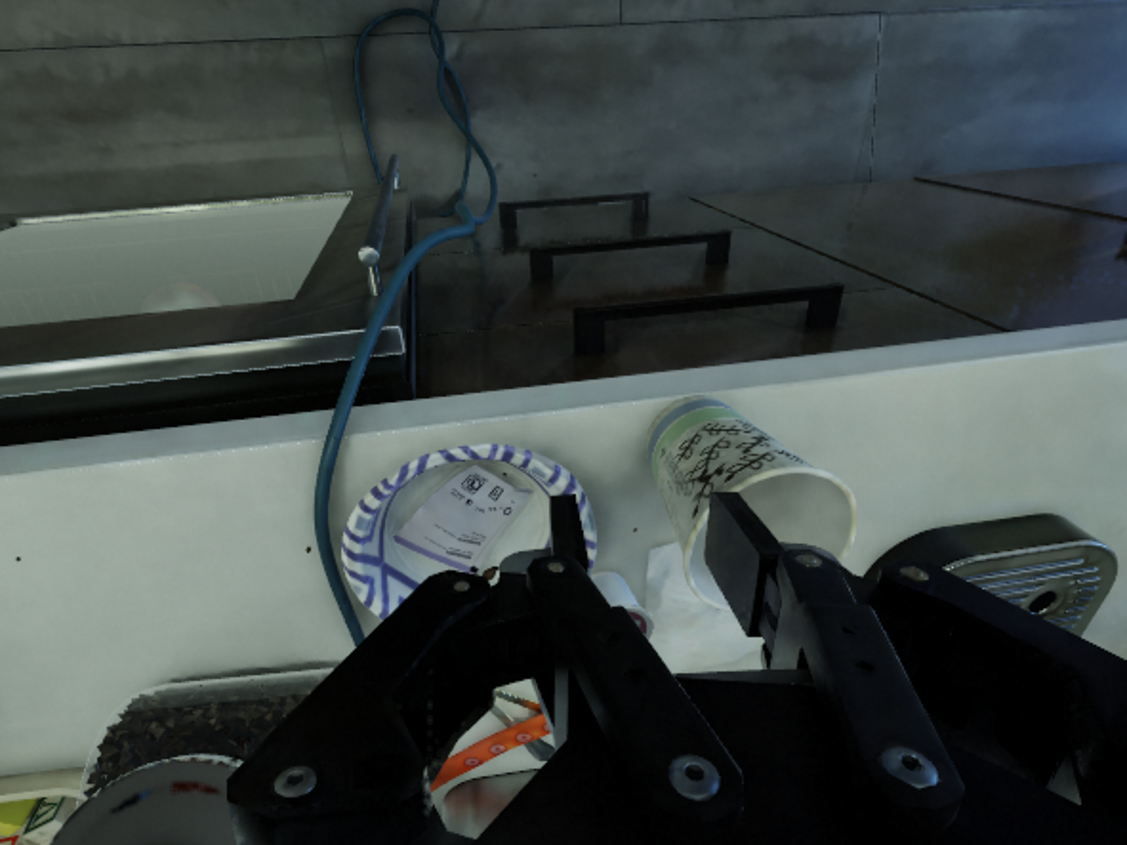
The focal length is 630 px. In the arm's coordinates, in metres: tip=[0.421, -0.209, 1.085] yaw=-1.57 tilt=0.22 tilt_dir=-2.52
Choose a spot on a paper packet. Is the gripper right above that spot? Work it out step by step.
Paper packet: at (450, 533)
Where the gripper would land: (453, 156)
Error right in the image ≈ -0.053 m
Error up in the image ≈ -0.138 m
Image right, in the arm's axes = (cos(yaw), sin(yaw)) = (cos(-1.57), sin(-1.57)) = (0.001, -1.000)
Image up, in the arm's axes = (-sin(yaw), cos(yaw)) = (1.000, 0.001)
Move = error right × image right + error up × image up = -0.053 × (0.001, -1.000) + (-0.138) × (1.000, 0.001) = (-0.138, 0.053) m
New position = tip + move = (0.421, -0.209) + (-0.138, 0.053) = (0.283, -0.156) m
Distance to move = √((-0.138)² + 0.053²) = 0.148 m
Lined up (within 0.02 m)? 0.148 ≥ 0.02, so no
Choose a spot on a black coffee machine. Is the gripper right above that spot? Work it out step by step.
Black coffee machine: at (1015, 536)
Where the gripper would land: (453, 156)
Error right in the image ≈ 0.367 m
Error up in the image ≈ -0.178 m
Image right, in the arm's axes = (cos(yaw), sin(yaw)) = (cos(-1.57), sin(-1.57)) = (0.001, -1.000)
Image up, in the arm's axes = (-sin(yaw), cos(yaw)) = (1.000, 0.001)
Move = error right × image right + error up × image up = 0.367 × (0.001, -1.000) + (-0.178) × (1.000, 0.001) = (-0.178, -0.367) m
New position = tip + move = (0.421, -0.209) + (-0.178, -0.367) = (0.243, -0.576) m
Distance to move = √((-0.178)² + (-0.367)²) = 0.408 m
Lined up (within 0.02 m)? 0.408 ≥ 0.02, so no
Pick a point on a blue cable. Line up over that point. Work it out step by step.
Blue cable: at (416, 254)
Where the gripper would land: (453, 156)
Error right in the image ≈ -0.059 m
Error up in the image ≈ 0.009 m, ignoring height (the point only appears below the landing spot because of the viewpoint)
Image right, in the arm's axes = (cos(yaw), sin(yaw)) = (cos(-1.57), sin(-1.57)) = (0.001, -1.000)
Image up, in the arm's axes = (-sin(yaw), cos(yaw)) = (1.000, 0.001)
Move = error right × image right + error up × image up = -0.059 × (0.001, -1.000) + 0.009 × (1.000, 0.001) = (0.009, 0.059) m
New position = tip + move = (0.421, -0.209) + (0.009, 0.059) = (0.430, -0.150) m
Distance to move = √(0.009² + 0.059²) = 0.060 m
Lined up before moving (within 0.02 m)? 0.060 ≥ 0.02, so no
